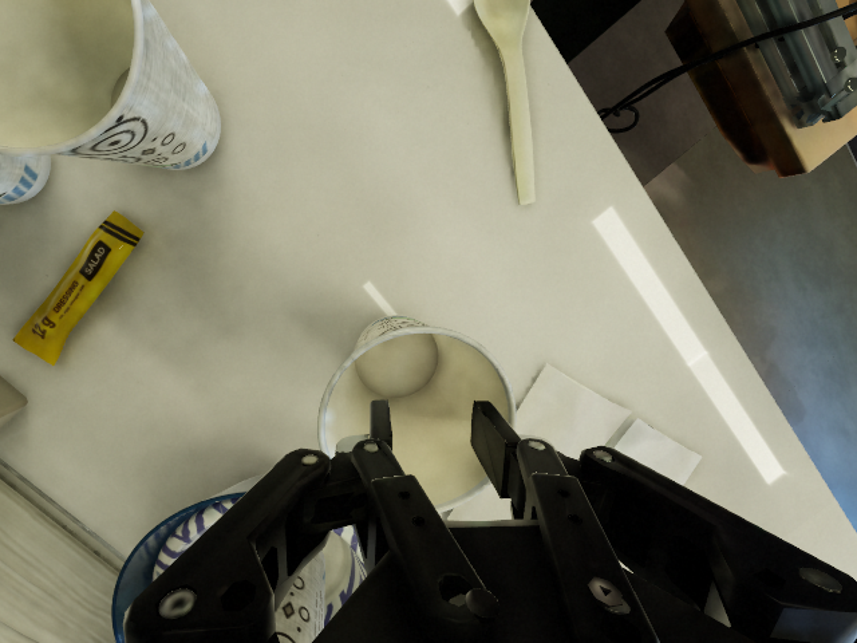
| left or right from the gripper to the cream spoon at 497,16 | right |
| gripper-frame offset to the yellow condiment packet at 42,332 | left: 23.4 centimetres, up: 2.0 centimetres and forward: 10.1 centimetres |
| fingers to the cream spoon at 497,16 forward along the approach axis | 11.2 centimetres |
| the spot at 181,264 offset from fingertips | left: 14.9 centimetres, up: 6.2 centimetres and forward: 11.3 centimetres |
| the spot at 201,4 alignment move from the gripper axis | left: 12.2 centimetres and up: 21.5 centimetres |
